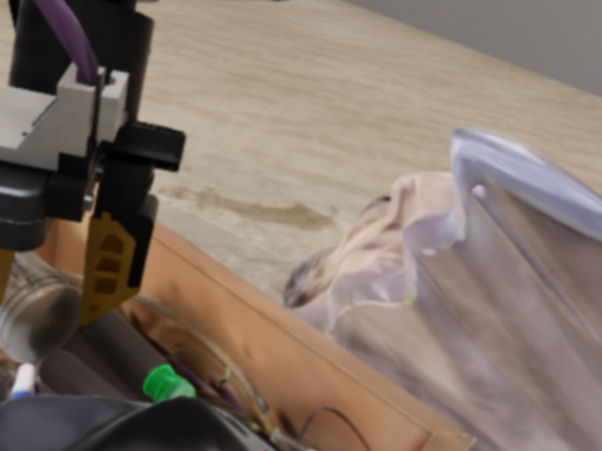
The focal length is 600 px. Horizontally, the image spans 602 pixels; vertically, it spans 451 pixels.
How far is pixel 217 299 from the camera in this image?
382mm

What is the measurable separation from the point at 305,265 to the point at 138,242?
0.989 ft

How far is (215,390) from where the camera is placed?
406 millimetres

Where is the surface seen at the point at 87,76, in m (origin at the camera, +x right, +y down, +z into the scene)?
(-0.061, -0.042, 0.164)

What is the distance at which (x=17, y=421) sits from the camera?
0.165 meters

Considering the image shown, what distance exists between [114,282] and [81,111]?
0.132 meters

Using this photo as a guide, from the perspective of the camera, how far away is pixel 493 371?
1.213 ft

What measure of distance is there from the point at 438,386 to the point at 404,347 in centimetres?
3.6

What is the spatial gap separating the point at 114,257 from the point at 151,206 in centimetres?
3.0

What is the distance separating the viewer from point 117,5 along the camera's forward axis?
231 mm

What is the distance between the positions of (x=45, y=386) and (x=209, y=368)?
0.352 ft

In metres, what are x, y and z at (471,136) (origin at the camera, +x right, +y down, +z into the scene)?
(0.097, -0.051, 0.354)

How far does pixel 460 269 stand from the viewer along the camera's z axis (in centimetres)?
34.2

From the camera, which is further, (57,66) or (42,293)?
(42,293)

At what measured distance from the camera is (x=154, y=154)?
24.1 cm

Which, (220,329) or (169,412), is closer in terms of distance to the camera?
(169,412)

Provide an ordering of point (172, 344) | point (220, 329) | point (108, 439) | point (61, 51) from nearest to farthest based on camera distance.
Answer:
point (108, 439) → point (61, 51) → point (220, 329) → point (172, 344)

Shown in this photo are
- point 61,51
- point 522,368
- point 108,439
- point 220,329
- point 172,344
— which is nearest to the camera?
point 108,439

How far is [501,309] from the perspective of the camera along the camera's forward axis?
1.145ft

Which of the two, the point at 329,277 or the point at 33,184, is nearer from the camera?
the point at 33,184

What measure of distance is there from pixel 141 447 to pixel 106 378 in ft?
0.745

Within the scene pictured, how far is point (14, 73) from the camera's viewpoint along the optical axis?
236mm

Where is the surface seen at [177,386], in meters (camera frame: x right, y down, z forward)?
(-0.074, 0.095, 0.351)
